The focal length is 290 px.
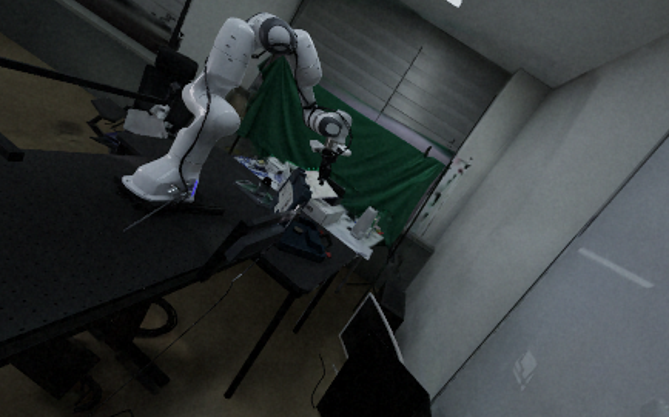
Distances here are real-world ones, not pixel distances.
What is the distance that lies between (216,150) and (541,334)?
2153mm

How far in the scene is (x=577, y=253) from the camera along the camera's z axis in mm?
1025

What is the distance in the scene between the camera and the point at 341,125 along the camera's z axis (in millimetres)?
1250

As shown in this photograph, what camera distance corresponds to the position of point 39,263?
0.71 meters

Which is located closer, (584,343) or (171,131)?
(584,343)

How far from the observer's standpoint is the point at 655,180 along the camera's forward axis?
2.825ft

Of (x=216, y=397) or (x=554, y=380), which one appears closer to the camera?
(x=554, y=380)

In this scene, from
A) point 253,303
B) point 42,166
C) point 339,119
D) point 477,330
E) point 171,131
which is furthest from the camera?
point 171,131

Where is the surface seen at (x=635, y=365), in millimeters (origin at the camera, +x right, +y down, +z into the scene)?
(781, 403, 633)

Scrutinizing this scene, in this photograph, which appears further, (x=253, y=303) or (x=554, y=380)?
(x=253, y=303)

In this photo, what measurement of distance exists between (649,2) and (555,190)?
1.03 m

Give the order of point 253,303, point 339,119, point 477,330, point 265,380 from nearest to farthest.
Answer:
point 339,119
point 477,330
point 265,380
point 253,303

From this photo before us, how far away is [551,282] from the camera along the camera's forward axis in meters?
1.07

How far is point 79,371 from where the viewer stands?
132.2 centimetres

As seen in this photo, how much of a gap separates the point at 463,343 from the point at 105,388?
1.61 m

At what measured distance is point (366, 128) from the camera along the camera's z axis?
8.648 feet

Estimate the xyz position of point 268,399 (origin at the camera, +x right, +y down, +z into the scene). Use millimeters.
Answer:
(-305, 999, 1577)

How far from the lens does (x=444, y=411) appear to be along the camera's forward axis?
49.49 inches

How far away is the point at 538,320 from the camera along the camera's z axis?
1.02 metres

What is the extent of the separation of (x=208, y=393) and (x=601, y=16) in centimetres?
297.2

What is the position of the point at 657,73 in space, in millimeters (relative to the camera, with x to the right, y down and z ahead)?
(1611, -670, 1177)

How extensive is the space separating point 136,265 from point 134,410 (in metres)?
0.86

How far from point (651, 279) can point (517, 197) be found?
122.6cm
